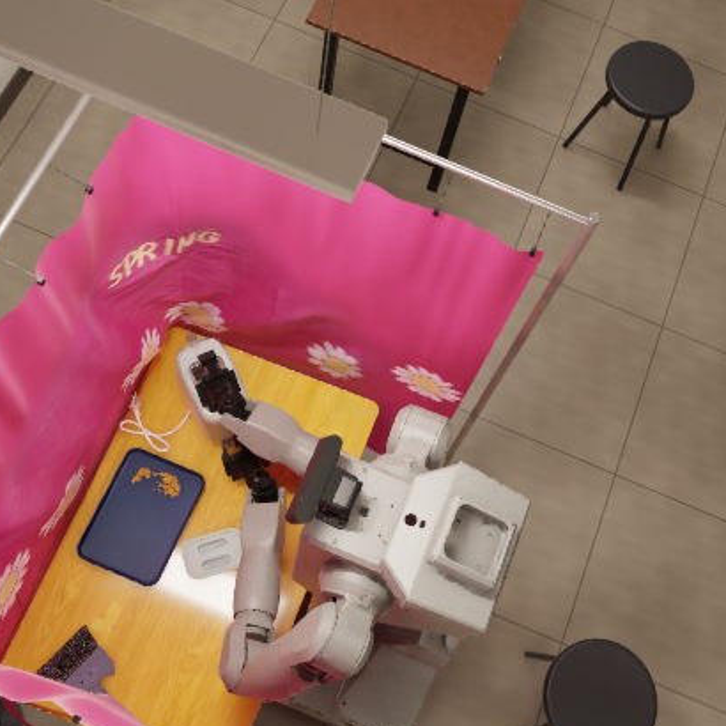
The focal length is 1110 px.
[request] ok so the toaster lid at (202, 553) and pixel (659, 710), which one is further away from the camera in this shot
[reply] pixel (659, 710)
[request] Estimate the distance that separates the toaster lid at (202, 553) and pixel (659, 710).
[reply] 1.6 metres
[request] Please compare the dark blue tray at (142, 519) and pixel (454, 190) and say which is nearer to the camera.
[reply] the dark blue tray at (142, 519)
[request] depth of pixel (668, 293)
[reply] 4.1 metres
